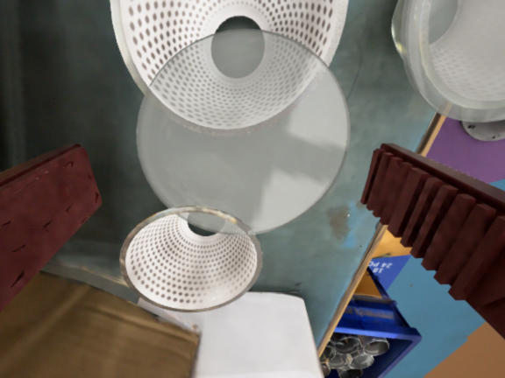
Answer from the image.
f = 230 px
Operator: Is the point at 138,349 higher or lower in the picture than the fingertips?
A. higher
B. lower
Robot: B. lower
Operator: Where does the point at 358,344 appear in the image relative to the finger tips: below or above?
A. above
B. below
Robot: B. below
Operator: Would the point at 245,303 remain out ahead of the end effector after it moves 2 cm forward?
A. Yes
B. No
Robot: A. Yes
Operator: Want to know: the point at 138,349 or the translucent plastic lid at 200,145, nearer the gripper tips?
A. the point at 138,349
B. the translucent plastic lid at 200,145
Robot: B. the translucent plastic lid at 200,145
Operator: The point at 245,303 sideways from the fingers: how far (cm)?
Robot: 0.9 cm right
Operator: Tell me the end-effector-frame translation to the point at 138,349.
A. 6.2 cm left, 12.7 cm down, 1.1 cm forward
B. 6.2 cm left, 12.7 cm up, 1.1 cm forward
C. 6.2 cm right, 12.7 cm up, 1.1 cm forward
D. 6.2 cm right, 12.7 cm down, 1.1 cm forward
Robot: A. 6.2 cm left, 12.7 cm down, 1.1 cm forward
